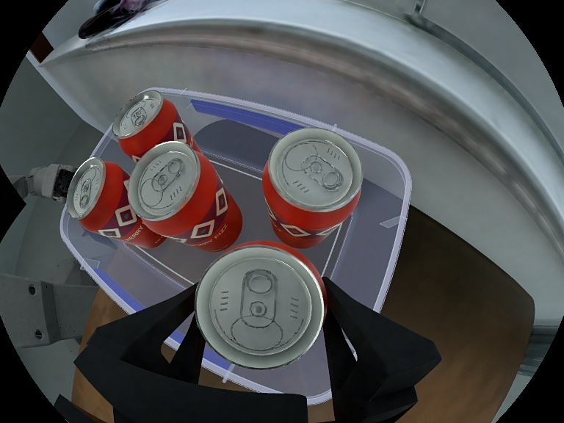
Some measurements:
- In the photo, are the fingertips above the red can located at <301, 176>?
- no
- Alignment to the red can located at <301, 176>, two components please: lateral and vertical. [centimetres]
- 2.1cm right; 5.9cm up
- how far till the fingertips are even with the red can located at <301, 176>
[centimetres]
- 2.3cm
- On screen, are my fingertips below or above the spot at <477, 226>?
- below
